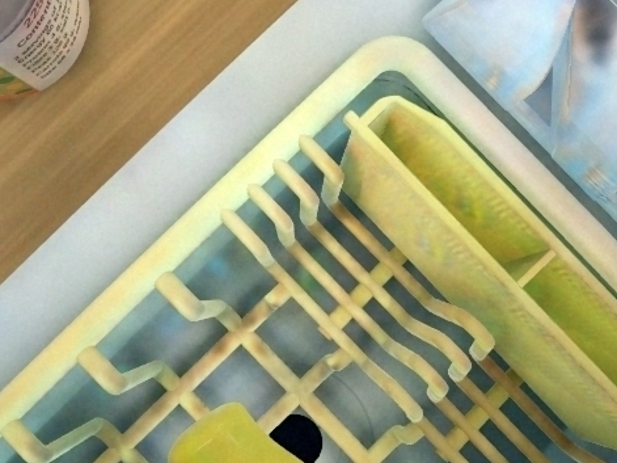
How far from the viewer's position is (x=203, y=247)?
21.6cm

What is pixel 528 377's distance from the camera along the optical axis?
218mm

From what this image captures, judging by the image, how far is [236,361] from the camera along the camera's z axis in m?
0.243

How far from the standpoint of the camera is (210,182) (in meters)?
0.191

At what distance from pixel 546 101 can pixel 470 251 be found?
42mm

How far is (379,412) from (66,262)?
109 mm

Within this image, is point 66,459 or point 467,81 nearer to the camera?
point 467,81

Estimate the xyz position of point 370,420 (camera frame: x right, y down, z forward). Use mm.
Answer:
(19, 59, 243)

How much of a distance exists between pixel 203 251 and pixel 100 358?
0.160 ft

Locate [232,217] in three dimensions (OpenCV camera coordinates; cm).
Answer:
(-1.8, -0.3, 18.5)

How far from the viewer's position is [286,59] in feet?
0.633

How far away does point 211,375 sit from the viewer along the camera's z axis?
243 mm

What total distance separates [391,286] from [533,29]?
9.6cm

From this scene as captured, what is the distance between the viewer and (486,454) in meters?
0.223

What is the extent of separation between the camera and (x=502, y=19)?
0.576ft

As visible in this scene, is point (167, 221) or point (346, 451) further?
point (346, 451)

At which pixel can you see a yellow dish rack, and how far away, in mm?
(604, 395), 187 mm

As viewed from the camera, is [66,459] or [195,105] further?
[66,459]
